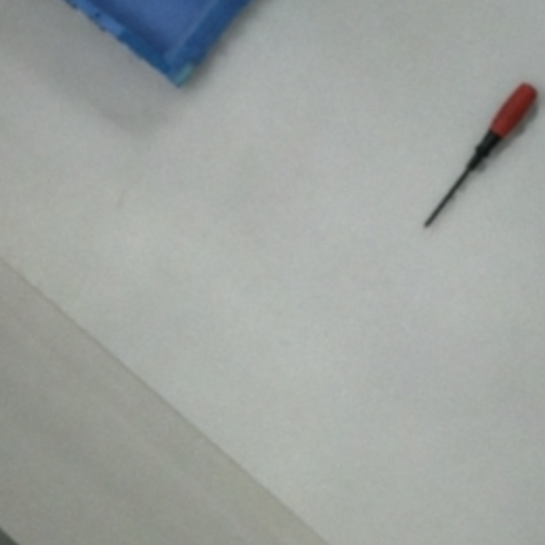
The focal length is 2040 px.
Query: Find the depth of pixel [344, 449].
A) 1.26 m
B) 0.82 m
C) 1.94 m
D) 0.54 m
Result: C)
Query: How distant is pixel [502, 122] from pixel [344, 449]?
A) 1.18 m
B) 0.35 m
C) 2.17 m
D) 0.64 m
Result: B)
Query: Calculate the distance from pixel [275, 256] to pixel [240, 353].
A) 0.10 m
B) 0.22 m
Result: A)
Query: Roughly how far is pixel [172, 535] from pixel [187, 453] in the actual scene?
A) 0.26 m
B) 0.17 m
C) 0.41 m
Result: C)
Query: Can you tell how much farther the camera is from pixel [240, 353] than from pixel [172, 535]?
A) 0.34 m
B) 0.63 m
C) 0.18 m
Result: B)
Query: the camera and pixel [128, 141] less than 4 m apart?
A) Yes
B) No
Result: A)
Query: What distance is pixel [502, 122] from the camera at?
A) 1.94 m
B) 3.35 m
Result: A)
